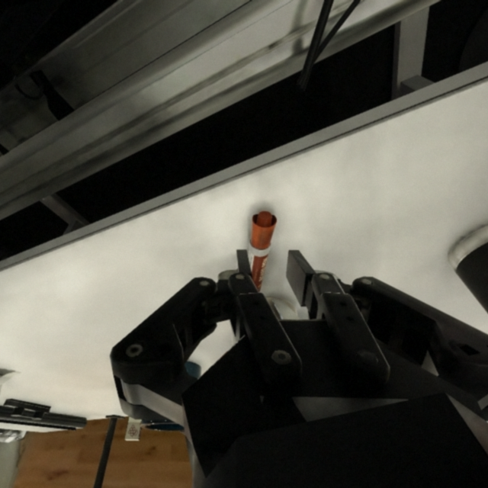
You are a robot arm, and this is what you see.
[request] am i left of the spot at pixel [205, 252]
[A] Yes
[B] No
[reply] B
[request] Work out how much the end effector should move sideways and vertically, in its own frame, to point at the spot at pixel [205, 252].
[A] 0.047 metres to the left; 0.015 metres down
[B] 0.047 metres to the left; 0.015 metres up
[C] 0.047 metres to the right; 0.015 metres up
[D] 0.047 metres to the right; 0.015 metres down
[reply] A
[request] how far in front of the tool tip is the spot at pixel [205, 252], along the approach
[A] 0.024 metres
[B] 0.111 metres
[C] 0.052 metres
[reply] C
